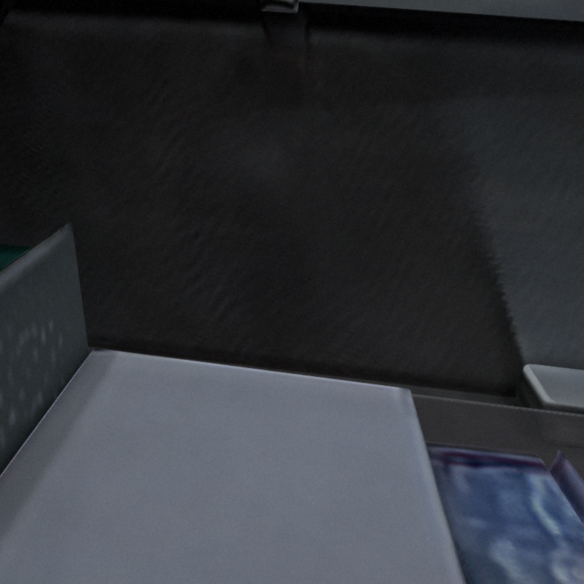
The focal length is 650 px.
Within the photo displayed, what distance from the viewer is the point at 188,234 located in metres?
0.391

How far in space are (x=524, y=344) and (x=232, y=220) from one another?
0.623ft

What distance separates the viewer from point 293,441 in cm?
20.6

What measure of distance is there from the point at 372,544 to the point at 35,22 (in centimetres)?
32.5

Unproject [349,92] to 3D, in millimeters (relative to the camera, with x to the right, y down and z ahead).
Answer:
(31, -109, 362)

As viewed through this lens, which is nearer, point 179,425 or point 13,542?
point 13,542

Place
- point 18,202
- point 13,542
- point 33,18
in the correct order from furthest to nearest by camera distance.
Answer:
point 18,202 → point 33,18 → point 13,542

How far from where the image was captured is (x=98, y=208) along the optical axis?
1.267ft

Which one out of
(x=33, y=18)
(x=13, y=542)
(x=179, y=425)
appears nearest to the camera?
(x=13, y=542)

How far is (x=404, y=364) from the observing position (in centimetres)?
41.7

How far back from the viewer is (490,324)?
0.407 metres

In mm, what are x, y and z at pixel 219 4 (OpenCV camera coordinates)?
(-39, -155, 347)

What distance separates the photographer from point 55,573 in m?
0.144

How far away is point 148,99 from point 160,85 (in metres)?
0.010

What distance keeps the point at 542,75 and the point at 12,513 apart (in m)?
0.329

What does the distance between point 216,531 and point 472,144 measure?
0.276 metres

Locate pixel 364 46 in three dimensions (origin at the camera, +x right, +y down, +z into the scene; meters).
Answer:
(0.038, -0.131, 0.354)

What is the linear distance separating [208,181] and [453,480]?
220mm

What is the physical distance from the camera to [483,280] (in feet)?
1.304

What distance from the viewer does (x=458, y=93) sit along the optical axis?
1.186 feet

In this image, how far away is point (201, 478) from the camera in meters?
0.182

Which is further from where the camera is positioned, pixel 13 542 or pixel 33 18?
pixel 33 18
